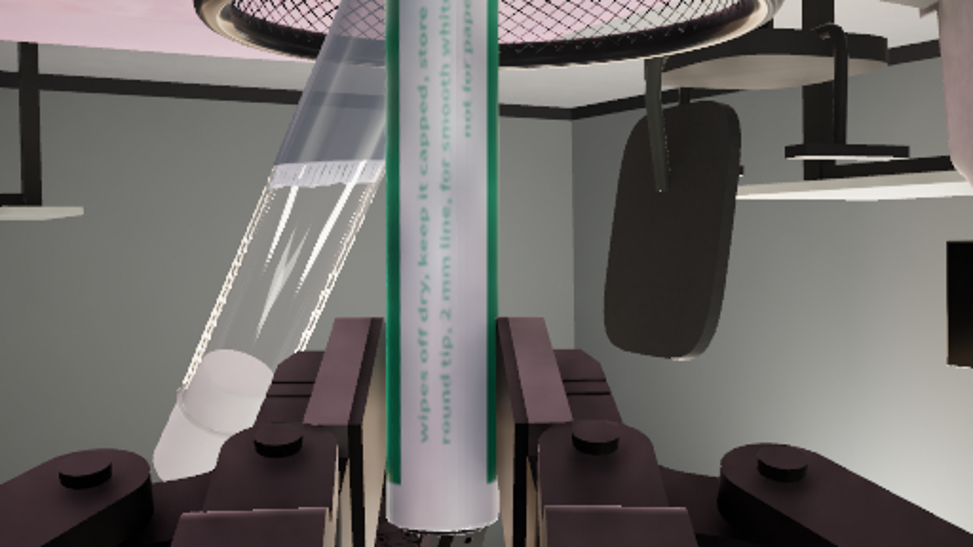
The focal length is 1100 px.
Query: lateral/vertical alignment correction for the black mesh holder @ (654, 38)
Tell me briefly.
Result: Shift 4 centimeters right and 4 centimeters up.
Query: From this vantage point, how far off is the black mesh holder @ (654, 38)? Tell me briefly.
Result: 20 centimeters from the camera.
